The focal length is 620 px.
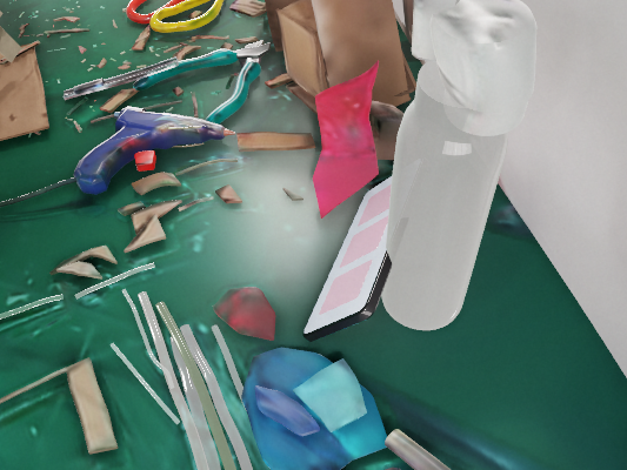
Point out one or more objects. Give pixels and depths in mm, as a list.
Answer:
- translucent bottle (488, 89): 301 mm
- translucent strip (192, 434): 405 mm
- smartphone (357, 294): 422 mm
- pink-red paper (351, 108): 541 mm
- cardboard offcut (81, 396): 421 mm
- blue hot glue gun (102, 166): 550 mm

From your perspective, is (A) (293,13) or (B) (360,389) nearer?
(B) (360,389)

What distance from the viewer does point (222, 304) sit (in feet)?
1.563

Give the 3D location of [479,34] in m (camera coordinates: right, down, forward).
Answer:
(0.077, -0.093, 0.291)

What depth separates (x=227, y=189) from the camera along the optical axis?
1.822 feet

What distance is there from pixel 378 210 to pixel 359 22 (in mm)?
185

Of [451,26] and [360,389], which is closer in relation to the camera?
[451,26]

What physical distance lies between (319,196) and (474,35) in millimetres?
258

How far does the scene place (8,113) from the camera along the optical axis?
632 mm

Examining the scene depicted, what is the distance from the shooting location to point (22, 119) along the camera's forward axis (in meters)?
0.624

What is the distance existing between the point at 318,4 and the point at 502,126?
0.860 feet

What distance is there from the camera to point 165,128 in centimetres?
57.9

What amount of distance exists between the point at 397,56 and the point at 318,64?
3.26 inches

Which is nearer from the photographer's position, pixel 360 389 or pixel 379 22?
pixel 360 389

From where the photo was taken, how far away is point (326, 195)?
53.1 centimetres

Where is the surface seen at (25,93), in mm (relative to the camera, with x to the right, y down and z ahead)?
(-310, -153, 657)

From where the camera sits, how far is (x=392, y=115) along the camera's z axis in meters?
0.561

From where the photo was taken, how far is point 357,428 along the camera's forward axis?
40.6cm
